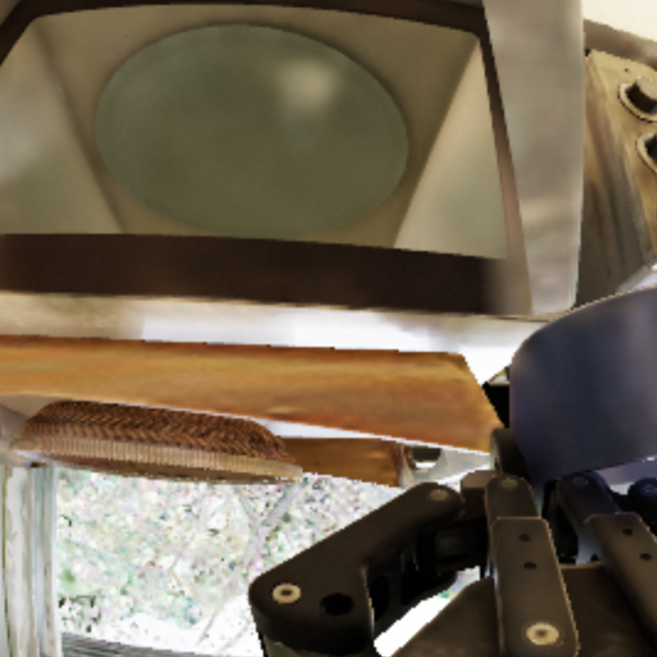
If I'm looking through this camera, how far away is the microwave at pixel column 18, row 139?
Approx. 34.1cm
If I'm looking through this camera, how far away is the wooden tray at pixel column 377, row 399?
Approx. 25.8cm
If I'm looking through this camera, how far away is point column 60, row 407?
Approx. 30.9cm
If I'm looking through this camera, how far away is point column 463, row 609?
Approx. 7.6cm
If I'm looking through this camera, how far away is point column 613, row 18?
Approx. 33.4cm
